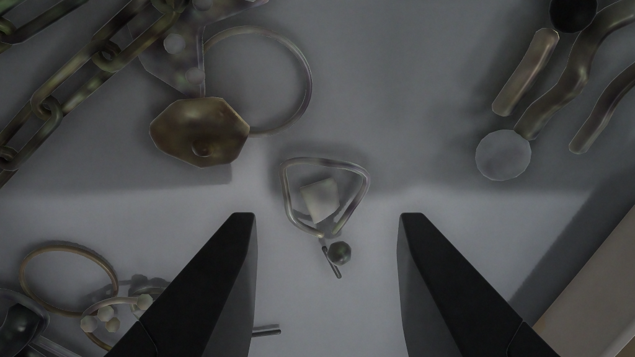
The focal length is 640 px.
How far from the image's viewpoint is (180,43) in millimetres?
110

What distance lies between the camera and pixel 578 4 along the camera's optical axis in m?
0.104

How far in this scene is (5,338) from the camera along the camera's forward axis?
0.489 feet

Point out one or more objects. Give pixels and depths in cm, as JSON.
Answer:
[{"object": "bronze chain necklace", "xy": [174, 11], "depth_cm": 10.5}, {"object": "gold earring", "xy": [211, 134], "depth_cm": 11.8}, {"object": "thin ring", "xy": [263, 134], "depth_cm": 12.5}, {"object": "beaded hoop", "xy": [87, 325], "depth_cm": 14.9}]

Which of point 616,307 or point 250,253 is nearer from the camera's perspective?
point 250,253

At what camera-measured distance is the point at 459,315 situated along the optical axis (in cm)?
8.9

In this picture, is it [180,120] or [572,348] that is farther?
[572,348]

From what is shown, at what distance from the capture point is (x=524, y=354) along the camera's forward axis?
8.1 centimetres

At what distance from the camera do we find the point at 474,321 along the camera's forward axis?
87 mm

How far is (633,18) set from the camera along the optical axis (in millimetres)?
107

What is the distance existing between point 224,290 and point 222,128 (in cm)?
3.4

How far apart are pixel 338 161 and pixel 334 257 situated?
0.021m

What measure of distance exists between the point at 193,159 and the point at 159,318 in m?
0.044

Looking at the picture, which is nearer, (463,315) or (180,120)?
(463,315)

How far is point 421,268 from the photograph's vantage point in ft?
0.327

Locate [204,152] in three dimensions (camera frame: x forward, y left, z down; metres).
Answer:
(0.120, 0.021, -0.005)

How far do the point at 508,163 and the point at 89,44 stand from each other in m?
0.078

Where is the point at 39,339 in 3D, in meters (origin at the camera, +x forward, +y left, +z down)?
(0.157, 0.068, 0.039)
